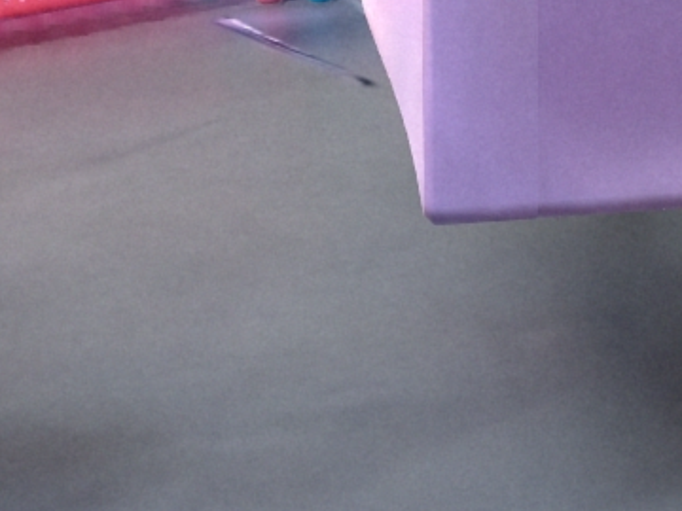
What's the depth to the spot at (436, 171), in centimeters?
That's 16.7 cm.
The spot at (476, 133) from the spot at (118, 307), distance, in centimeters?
Roughly 18.1 cm.
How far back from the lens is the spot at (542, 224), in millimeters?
It's roughly 361 mm from the lens.
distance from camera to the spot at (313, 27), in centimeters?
Close to 57.3 cm.
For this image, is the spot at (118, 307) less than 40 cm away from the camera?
yes
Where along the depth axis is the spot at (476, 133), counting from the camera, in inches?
That's 6.5 in.
